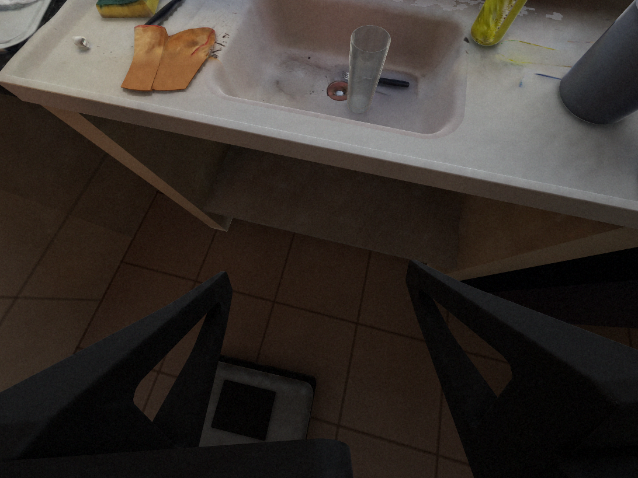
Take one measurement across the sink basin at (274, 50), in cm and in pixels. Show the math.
True span ≈ 47.6 cm
Opposite edges: (225, 32), (466, 80)
Span in the image = √((466 − 225)² + (80 − 32)²) = 246 px
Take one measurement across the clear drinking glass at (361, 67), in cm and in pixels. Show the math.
True span ≈ 6.0 cm
Opposite edges: (349, 64), (380, 74)
Span in the image = √((380 − 349)² + (74 − 64)²) = 33 px
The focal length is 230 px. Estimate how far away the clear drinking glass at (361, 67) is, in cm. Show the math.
Distance from the camera = focal length × true span ÷ span in the image = 230 × 6.0 ÷ 33 = 41.8 cm
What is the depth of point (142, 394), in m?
1.025
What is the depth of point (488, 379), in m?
1.037
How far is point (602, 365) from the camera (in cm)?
4.5
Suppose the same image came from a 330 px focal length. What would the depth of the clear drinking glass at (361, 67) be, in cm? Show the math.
Distance from the camera = focal length × true span ÷ span in the image = 330 × 6.0 ÷ 33 = 60.0 cm
